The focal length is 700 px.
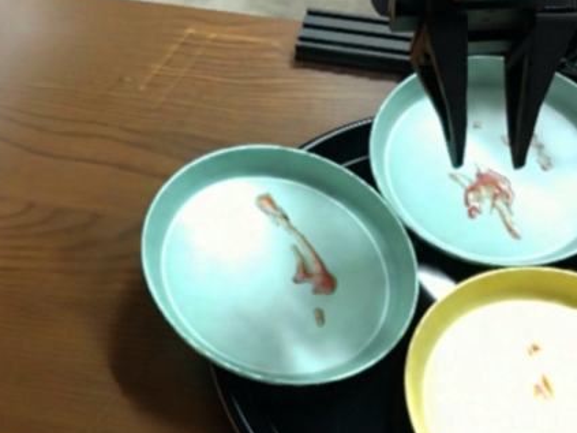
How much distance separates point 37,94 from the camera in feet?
2.010

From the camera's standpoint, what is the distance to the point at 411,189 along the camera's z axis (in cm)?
53.3

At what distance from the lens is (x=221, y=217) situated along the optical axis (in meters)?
0.489

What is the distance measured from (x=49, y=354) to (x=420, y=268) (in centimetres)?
25.9

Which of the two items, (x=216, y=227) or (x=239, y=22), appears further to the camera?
(x=239, y=22)

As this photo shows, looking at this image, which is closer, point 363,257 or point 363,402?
point 363,402

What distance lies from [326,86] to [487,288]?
0.243m

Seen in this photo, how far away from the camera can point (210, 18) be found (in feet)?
2.256

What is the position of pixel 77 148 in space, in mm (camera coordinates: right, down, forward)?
(-174, -56, 572)

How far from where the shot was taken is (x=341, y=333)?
1.493 feet

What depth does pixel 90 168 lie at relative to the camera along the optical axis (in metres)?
0.558

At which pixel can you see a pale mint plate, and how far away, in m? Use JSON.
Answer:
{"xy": [261, 267], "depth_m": 0.472}

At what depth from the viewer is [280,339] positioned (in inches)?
17.42

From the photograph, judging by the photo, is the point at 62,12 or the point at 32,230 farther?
the point at 62,12

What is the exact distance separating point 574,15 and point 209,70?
355 mm

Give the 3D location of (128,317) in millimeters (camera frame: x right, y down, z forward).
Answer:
(-108, 69, 471)

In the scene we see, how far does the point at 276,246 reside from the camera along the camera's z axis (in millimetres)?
485

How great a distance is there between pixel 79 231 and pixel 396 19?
276 millimetres
